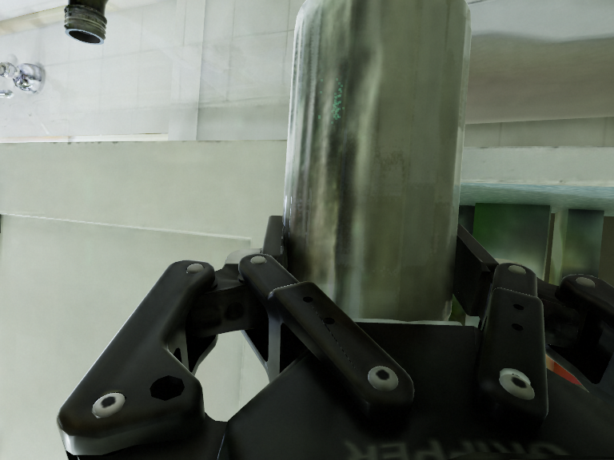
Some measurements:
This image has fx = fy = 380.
d(the spot at pixel x=231, y=158, the dark glass bottle seen at x=86, y=27) - 20.6 centimetres.
the dark glass bottle seen at x=86, y=27 camera range - 35.0 centimetres.
less depth (the spot at pixel x=231, y=158 vs the spot at pixel x=272, y=230) - The spot at pixel x=272, y=230.
true distance the spot at pixel x=352, y=371 to the spot at pixel x=180, y=330 - 4.4 centimetres.
